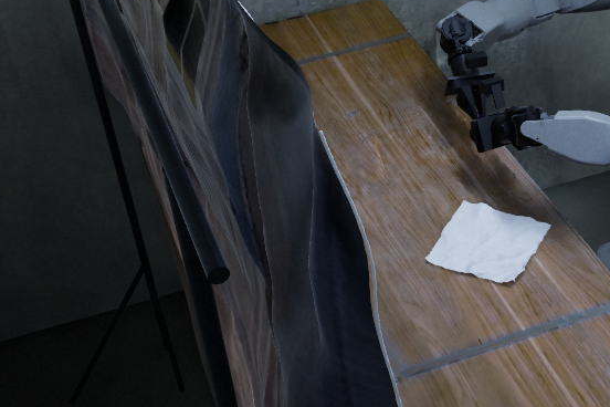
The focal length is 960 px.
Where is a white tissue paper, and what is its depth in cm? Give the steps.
Location: (475, 235)
Opposite edges: (443, 229), (531, 255)
Size in pixels = √((531 - 443)² + (255 - 229)²) = 92 px
Real size ≈ 18.2 cm
Depth = focal length · real size / size in pixels = 960 · 18.2 / 92 = 189.9 cm
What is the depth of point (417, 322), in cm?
173.7
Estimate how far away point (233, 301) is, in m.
1.56
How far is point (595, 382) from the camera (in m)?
1.62
